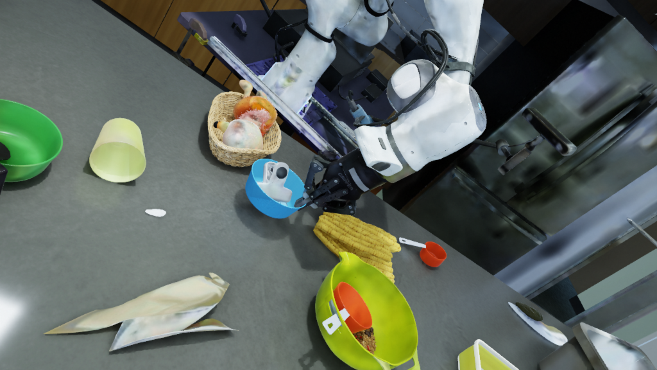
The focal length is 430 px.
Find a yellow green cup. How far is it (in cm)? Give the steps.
Position in the image: (124, 160)
Edge pixels: (108, 181), (135, 123)
Size in pixels = √((135 - 108)² + (181 - 123)²) = 64 px
Actual size ≈ 10.0 cm
Distance from the camera = focal length · actual size / size in pixels = 430 · 10.0 / 64 = 67.2 cm
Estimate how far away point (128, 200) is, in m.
0.66
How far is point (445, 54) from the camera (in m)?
0.66
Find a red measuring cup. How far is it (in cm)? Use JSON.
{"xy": [434, 252], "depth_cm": 113.8}
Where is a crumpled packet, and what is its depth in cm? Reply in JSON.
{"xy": [186, 306], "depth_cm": 56.9}
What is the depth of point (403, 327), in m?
0.76
